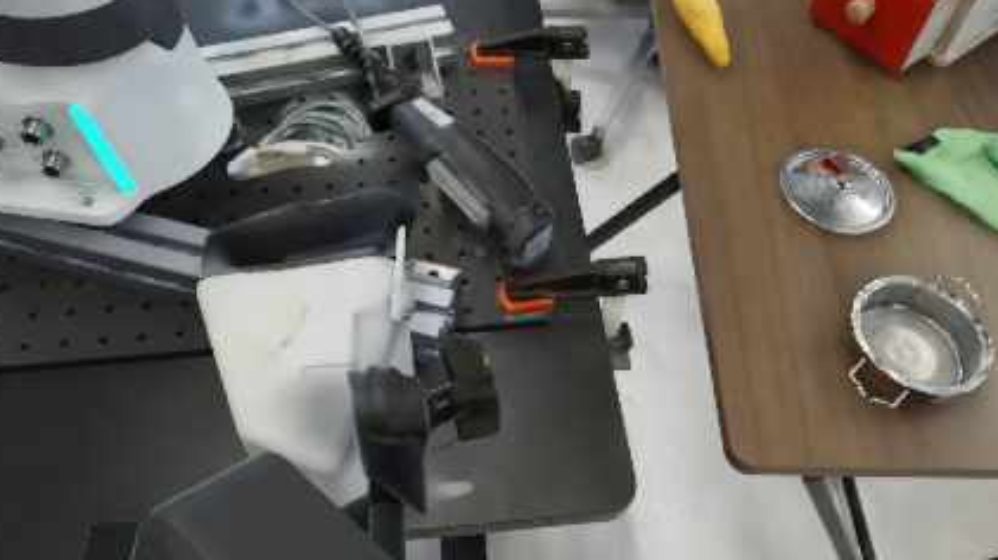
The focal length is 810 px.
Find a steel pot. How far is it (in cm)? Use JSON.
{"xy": [916, 357], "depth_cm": 60.9}
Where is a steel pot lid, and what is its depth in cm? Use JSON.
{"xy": [811, 191], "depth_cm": 70.1}
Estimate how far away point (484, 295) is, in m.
0.599
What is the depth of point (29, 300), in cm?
57.2
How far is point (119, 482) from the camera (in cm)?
51.0
